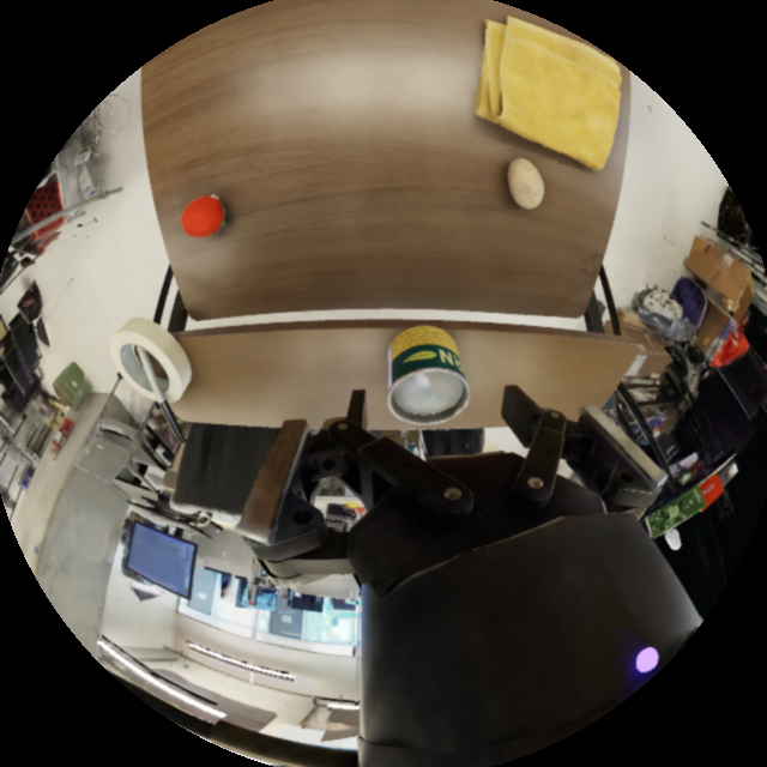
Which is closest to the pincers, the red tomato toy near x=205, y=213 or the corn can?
That's the corn can.
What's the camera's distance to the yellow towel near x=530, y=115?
It's roughly 6.1 inches from the lens.
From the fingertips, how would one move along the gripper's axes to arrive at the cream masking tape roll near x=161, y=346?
Head 10.0 inches left, 0.9 inches up and 2.3 inches forward.
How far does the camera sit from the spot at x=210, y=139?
I'd say 7.2 inches.
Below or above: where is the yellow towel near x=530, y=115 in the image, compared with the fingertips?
In the image, the yellow towel near x=530, y=115 is above the fingertips.
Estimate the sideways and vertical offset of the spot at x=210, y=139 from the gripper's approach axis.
The in-plane displacement from the gripper axis to the spot at x=210, y=139 amounts to 9.1 inches left and 10.3 inches up.
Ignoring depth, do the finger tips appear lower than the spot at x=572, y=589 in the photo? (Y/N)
N.
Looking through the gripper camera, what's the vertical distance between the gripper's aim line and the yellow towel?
Should be 10.4 inches up.
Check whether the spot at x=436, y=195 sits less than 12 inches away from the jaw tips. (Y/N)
Y
